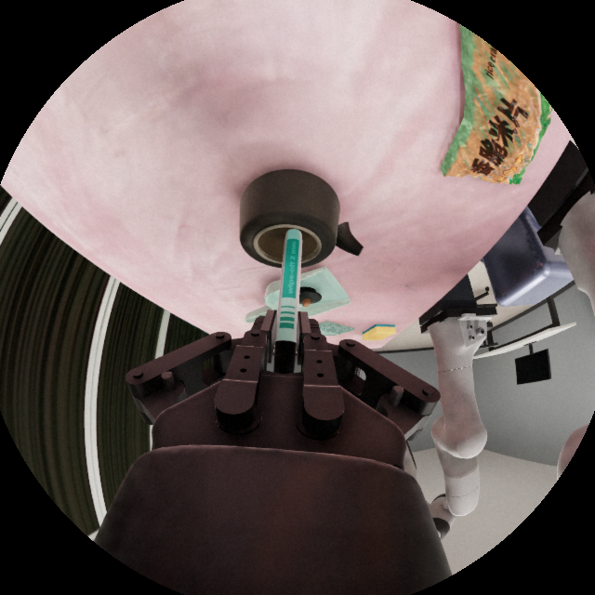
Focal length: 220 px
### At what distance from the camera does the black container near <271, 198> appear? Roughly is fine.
around 6 inches

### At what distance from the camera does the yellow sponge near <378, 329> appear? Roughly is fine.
around 23 inches

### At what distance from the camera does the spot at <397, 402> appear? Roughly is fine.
around 3 inches

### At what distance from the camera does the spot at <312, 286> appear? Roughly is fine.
around 15 inches

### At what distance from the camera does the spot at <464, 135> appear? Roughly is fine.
around 4 inches

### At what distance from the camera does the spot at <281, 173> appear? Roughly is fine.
around 6 inches

